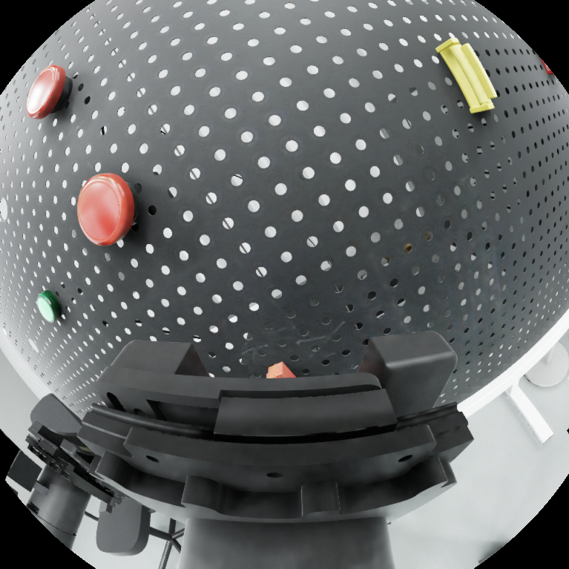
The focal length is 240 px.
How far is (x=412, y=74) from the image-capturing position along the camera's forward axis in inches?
3.12

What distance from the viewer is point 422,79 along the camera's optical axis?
0.08m

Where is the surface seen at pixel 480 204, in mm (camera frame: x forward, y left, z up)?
(279, -325, 133)

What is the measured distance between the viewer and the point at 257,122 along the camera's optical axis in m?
0.10

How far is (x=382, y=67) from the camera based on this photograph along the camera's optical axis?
0.08 metres

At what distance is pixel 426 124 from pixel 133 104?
163mm

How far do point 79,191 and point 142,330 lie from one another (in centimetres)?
10.6

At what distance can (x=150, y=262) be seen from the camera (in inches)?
4.87

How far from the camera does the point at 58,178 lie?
0.313 ft

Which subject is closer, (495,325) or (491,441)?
(495,325)

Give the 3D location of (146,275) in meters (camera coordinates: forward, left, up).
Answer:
(0.127, 0.084, 0.005)

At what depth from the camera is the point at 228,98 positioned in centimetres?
8.9

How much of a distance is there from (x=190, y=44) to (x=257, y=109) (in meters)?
0.06

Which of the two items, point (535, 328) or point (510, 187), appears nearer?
point (510, 187)

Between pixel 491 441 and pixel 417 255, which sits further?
pixel 491 441

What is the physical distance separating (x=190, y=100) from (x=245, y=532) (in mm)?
159

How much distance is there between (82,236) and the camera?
114mm
